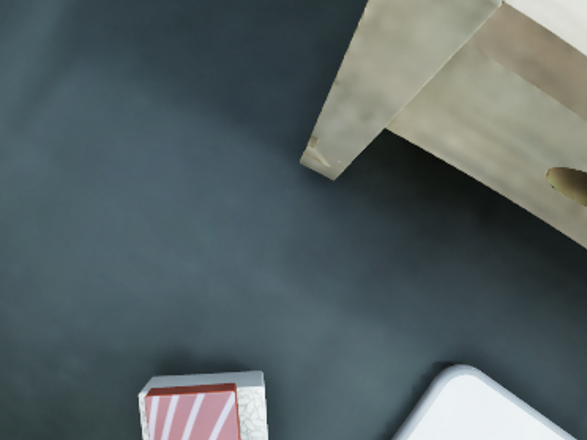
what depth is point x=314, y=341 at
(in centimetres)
17
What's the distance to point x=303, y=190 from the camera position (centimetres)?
17
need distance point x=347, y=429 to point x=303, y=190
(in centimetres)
8
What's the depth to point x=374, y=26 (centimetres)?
7
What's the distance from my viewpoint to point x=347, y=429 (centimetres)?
17
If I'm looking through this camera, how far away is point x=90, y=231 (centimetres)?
17
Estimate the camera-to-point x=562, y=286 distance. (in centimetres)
18
